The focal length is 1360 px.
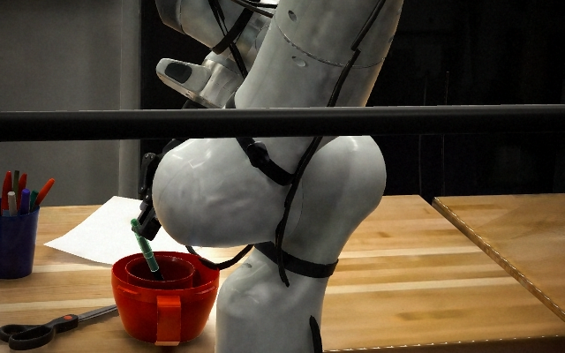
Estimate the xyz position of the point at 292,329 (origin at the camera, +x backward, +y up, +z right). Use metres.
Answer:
(-1.366, -0.154, 0.010)

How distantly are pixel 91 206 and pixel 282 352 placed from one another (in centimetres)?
87.3

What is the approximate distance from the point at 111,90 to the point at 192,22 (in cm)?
138.1

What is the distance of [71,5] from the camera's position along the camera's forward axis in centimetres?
290.4

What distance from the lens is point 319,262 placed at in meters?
1.364

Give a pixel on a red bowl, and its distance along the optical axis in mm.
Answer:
(146, 315), 1662 mm

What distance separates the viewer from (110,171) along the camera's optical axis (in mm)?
2982

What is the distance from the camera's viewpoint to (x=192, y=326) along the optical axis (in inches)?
66.39

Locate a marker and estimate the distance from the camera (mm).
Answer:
[156, 273], 1684 mm

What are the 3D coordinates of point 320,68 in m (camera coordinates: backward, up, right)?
(-1.214, 0.096, 0.034)

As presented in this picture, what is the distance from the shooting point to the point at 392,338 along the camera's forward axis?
1.751m

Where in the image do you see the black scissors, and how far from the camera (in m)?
(27, 343), 1.638 m

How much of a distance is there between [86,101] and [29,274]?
1.112 m

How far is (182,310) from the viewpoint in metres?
1.661

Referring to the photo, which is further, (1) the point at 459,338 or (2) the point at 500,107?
(1) the point at 459,338

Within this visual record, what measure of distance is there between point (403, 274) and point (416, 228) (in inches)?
8.38

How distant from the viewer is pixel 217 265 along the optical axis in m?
1.721

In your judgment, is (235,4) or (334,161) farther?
(235,4)

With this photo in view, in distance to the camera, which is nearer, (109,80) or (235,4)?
(235,4)

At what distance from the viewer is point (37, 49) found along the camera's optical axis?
2.960 metres
